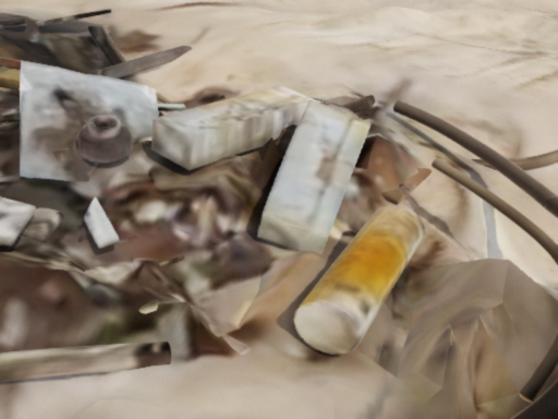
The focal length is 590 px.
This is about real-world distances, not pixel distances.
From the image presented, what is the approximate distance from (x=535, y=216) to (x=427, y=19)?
0.514ft

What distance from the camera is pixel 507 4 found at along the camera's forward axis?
338 mm

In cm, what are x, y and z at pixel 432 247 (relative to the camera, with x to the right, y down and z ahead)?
(4.1, 1.0, 15.9)

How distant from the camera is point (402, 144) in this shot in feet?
0.627

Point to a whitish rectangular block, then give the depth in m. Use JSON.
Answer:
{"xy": [312, 175], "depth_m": 0.153}

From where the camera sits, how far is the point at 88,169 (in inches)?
6.21

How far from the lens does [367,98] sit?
21.4 centimetres

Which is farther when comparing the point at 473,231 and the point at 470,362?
the point at 473,231

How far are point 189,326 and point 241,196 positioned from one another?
44 millimetres

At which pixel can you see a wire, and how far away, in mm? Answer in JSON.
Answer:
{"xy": [543, 198], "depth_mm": 153}

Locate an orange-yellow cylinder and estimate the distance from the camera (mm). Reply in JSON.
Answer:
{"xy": [358, 280], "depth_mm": 121}

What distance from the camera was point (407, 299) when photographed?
14.8 cm

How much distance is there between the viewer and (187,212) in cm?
15.1

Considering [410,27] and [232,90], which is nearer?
[232,90]

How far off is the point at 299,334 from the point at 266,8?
0.771ft

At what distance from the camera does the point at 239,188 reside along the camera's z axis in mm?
156

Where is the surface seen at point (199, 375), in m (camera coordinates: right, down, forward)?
(-0.015, 0.032, 0.115)

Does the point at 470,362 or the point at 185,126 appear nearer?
the point at 470,362

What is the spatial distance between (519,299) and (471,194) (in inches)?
2.11

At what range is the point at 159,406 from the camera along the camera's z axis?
106mm
